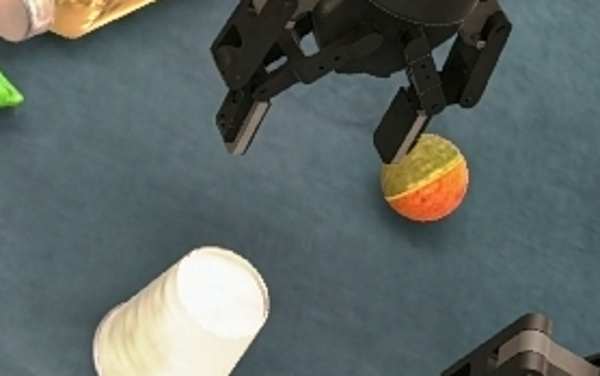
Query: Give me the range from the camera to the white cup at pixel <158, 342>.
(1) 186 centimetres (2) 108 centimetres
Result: 2
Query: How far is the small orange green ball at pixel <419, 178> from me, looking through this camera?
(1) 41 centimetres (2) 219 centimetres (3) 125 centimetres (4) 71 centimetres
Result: 3
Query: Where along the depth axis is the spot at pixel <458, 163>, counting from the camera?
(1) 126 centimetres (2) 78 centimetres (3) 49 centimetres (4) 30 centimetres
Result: 1
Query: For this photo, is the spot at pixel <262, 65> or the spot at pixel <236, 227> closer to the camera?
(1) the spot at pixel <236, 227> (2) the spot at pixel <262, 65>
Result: 2
